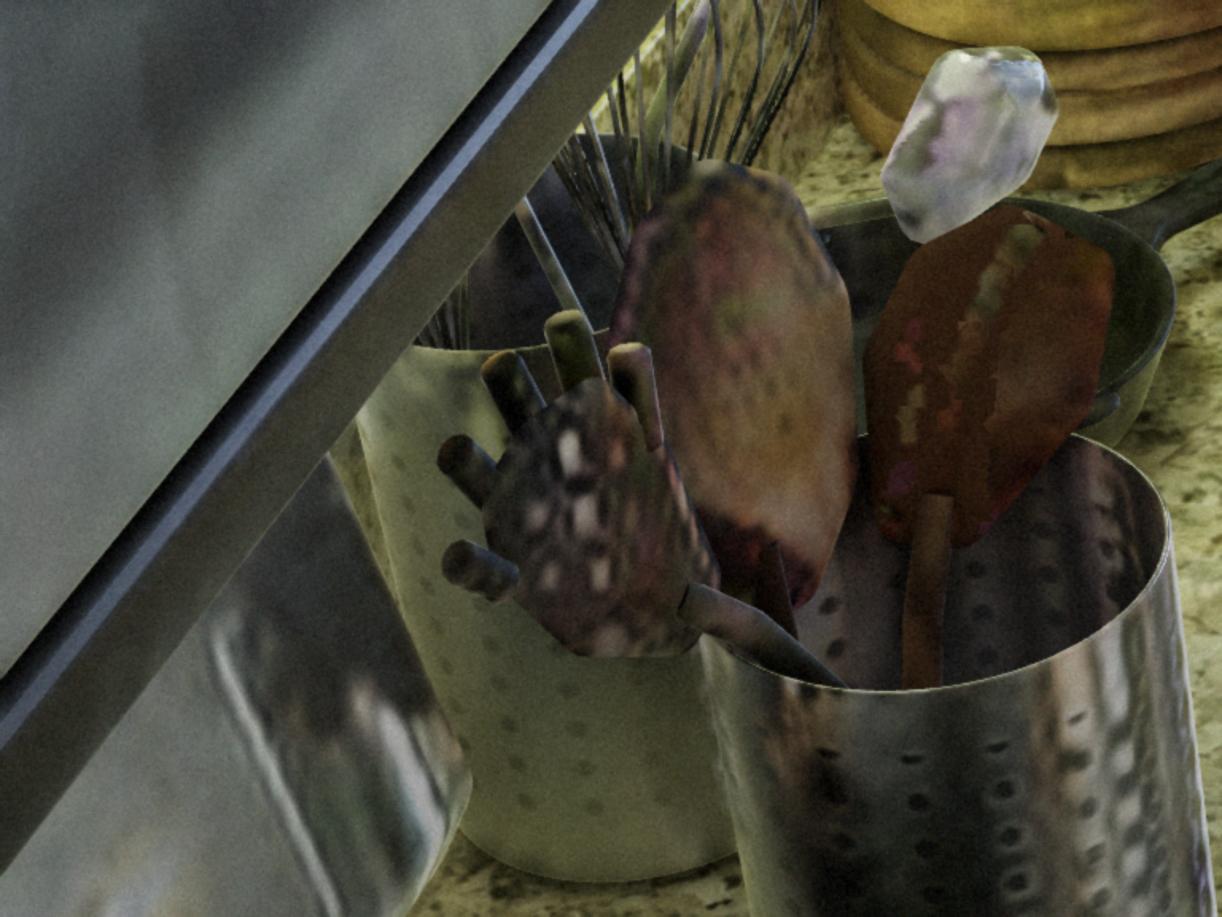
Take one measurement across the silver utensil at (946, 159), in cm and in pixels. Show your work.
Physical size ~ 3.2 cm
Opposite edges: (903, 122), (995, 203)
Size in pixels = sqrt((995 - 903)**2 + (203 - 122)**2) = 123 px
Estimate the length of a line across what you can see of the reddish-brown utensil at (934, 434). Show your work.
Physical size ~ 4.6 cm
Opposite edges: (865, 400), (1029, 482)
Size in pixels = sqrt((1029 - 865)**2 + (482 - 400)**2) = 183 px
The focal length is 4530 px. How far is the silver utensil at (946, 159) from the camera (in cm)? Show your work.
Depth = focal length * physical size / size in pixels = 4530 * 3.2 / 123 = 117.9 cm
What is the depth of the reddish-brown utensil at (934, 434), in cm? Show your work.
Depth = focal length * physical size / size in pixels = 4530 * 4.6 / 183 = 113.9 cm
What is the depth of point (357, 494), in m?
1.325
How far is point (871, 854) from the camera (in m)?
1.056
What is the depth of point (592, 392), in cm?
99.8
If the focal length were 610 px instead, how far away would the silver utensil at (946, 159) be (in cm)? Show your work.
Depth = focal length * physical size / size in pixels = 610 * 3.2 / 123 = 15.9 cm
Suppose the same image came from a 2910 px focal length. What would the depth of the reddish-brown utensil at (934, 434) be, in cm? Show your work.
Depth = focal length * physical size / size in pixels = 2910 * 4.6 / 183 = 73.1 cm
